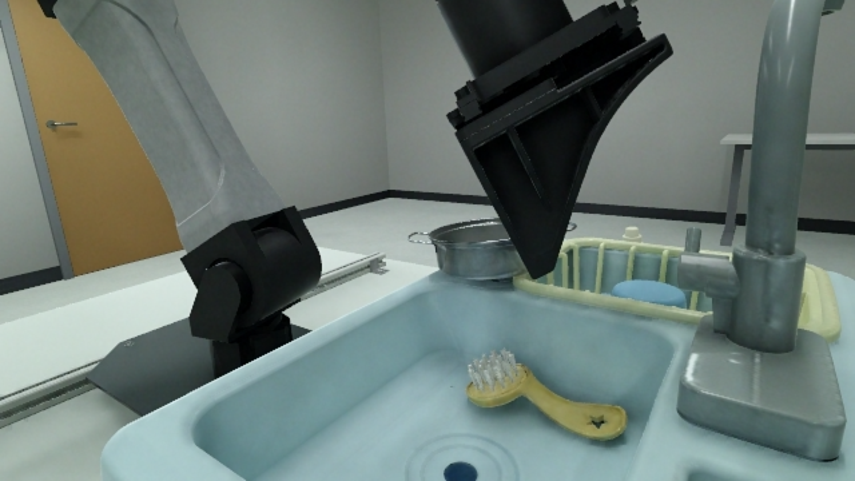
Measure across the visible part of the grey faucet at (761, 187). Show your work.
Physical span ≈ 15.6 cm
Endpoints: (761, 45), (761, 445)
Span in the image = 445 − 45 = 400 px
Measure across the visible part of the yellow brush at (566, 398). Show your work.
Physical span ≈ 9.5 cm
Endpoints: (467, 369), (626, 416)
Span in the image = √((626 − 467)² + (416 − 369)²) = 166 px
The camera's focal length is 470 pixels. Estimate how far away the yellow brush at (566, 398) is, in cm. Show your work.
Distance from the camera = focal length × physical span ÷ span in the image = 470 × 9.5 ÷ 166 = 26.9 cm
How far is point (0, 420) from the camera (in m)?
0.360
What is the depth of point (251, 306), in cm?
32.4
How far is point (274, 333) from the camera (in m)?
0.363
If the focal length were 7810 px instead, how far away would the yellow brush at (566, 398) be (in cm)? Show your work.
Distance from the camera = focal length × physical span ÷ span in the image = 7810 × 9.5 ÷ 166 = 447.0 cm
